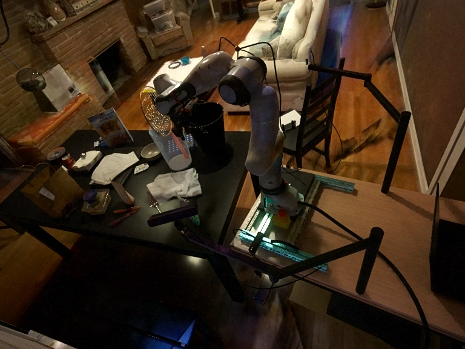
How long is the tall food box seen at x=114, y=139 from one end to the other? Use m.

0.31

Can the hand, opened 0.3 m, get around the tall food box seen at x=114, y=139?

yep

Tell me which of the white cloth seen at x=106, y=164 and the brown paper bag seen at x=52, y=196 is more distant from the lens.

white cloth

